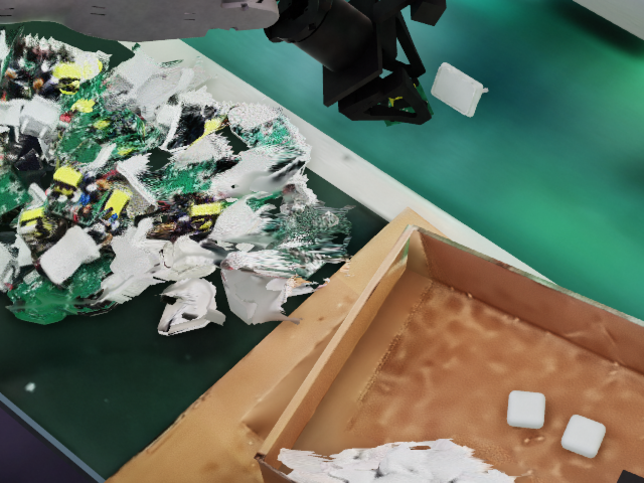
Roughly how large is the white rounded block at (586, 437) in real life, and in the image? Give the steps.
True size: about 3.0 cm
Edge pixels: (565, 429), (600, 443)
Size in pixels = sqrt((600 - 565)^2 + (443 - 429)^2) = 38 px
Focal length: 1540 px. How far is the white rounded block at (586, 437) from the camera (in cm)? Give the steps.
Depth = focal length * true size / size in pixels = 1540 * 3.0 / 38 = 121.6 cm
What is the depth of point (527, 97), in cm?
147.1
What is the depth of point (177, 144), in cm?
143.7
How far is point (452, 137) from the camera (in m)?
1.447
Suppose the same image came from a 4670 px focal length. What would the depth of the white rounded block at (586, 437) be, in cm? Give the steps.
Depth = focal length * true size / size in pixels = 4670 * 3.0 / 38 = 368.7 cm
